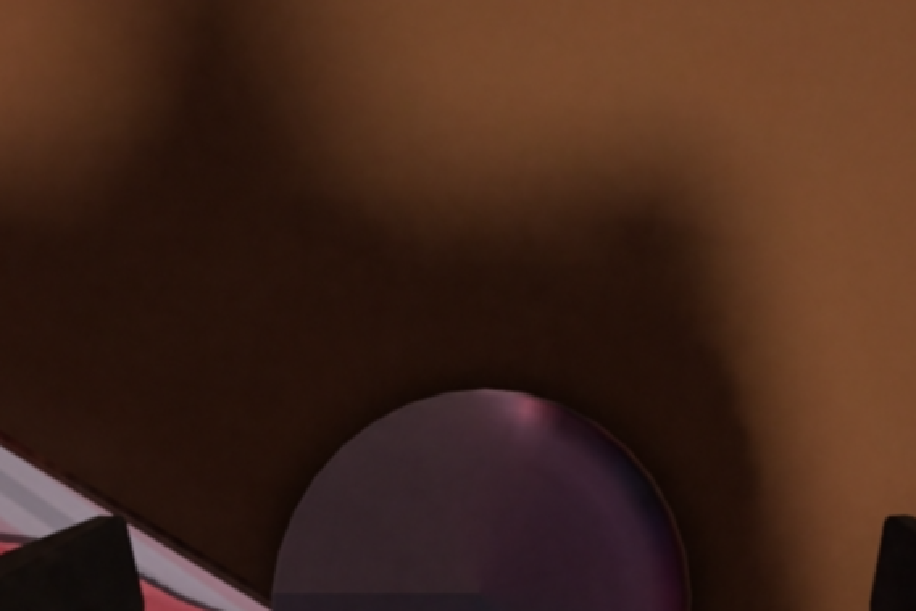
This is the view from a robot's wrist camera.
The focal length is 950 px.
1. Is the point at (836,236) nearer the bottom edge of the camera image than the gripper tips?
no
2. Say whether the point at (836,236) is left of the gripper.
no
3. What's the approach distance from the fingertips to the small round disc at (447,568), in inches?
0.5 inches
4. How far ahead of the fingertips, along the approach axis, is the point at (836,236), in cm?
5.5 centimeters
